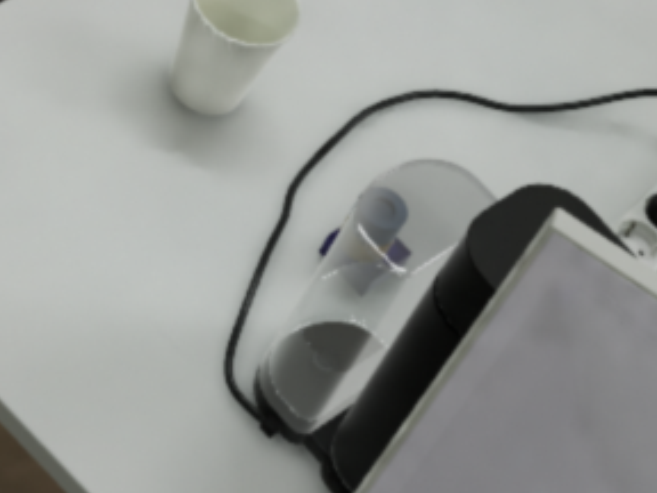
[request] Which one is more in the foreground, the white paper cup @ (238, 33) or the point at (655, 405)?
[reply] The closer one is the point at (655, 405).
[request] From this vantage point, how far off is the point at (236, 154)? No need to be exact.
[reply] It's about 2.2m away.
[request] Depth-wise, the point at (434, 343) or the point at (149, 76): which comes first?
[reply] The point at (434, 343) is closer.
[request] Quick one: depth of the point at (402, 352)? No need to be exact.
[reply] I'd estimate 2.0m.
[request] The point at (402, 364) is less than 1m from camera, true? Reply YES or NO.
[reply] NO
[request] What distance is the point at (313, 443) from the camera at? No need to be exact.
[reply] Around 2.1m.
